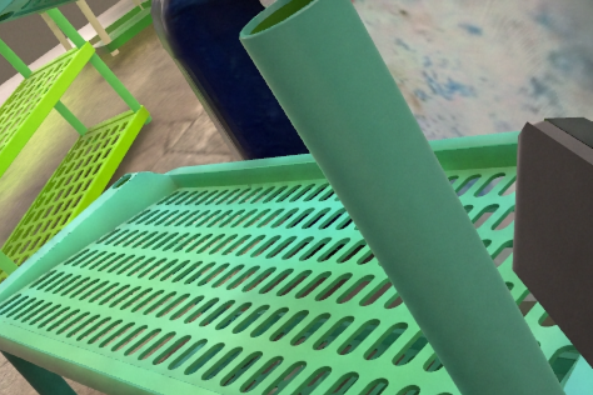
Question: State the distance between the gripper fingertips and the green shelf near (x=134, y=376).
Answer: ~334 millimetres.

Question: Along the line the hand is pointing, how far ahead of the fingertips does the green leg near (x=454, y=263) lie?
Answer: ~77 millimetres.

Question: By how much should the gripper move forward to bring its tips level with the surface at (x=437, y=321)?
Answer: ~80 millimetres.

Question: Check whether the green leg near (x=454, y=263) lies right of the TCP. Answer yes or no.
Answer: Yes.

